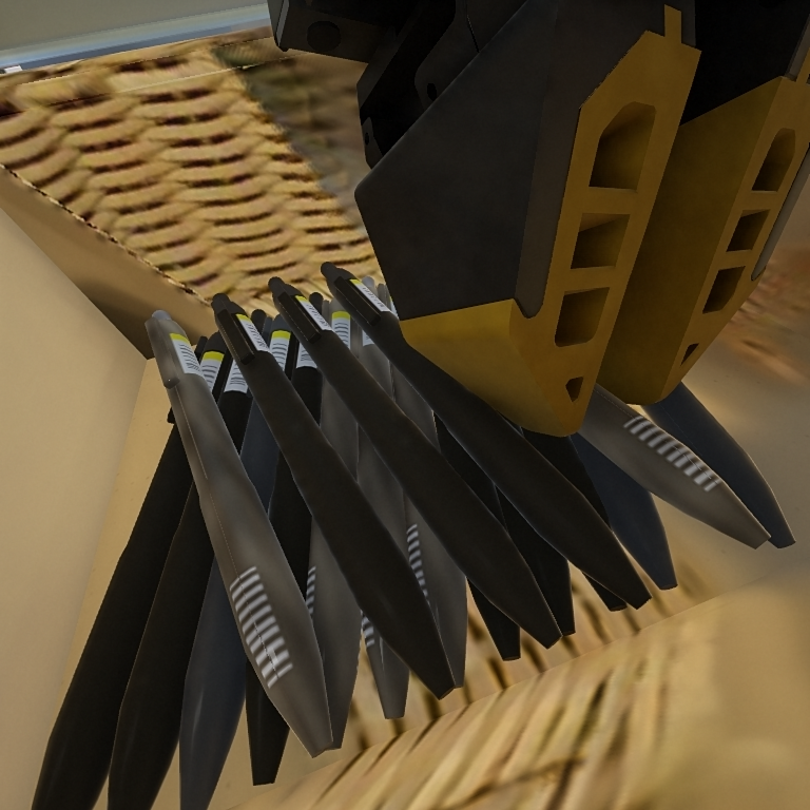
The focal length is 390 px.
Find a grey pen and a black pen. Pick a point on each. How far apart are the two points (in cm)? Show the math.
Grey pen: at (664, 459), depth ≈ 7.3 cm
Black pen: at (352, 526), depth ≈ 7.1 cm
Gap across the image ≈ 5.9 cm
Depth gap = 7.3 - 7.1 = 0.2 cm
Straight-line distance = √(gap across the image² + depth gap²) = √(5.9² + 0.2²) = 5.9 cm
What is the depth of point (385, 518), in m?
0.083
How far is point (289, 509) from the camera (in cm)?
8.7
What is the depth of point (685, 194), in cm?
7.7
